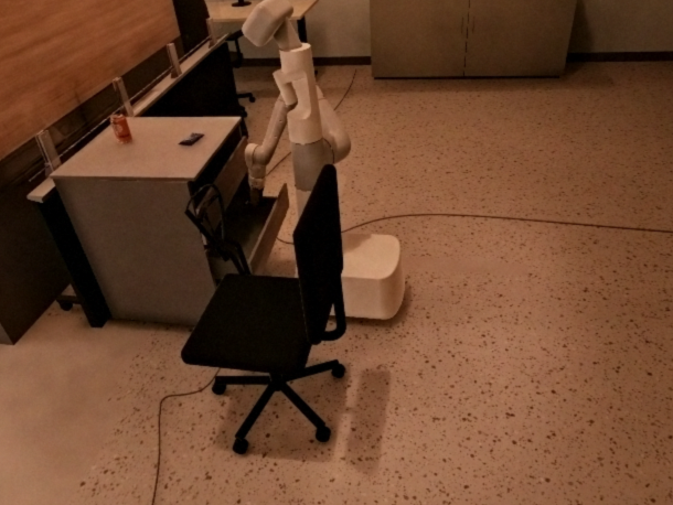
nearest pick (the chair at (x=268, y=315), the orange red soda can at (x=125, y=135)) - The chair
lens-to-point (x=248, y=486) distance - 1.90 m
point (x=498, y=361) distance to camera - 2.30 m
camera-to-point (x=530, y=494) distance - 1.81 m
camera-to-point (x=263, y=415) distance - 2.15 m
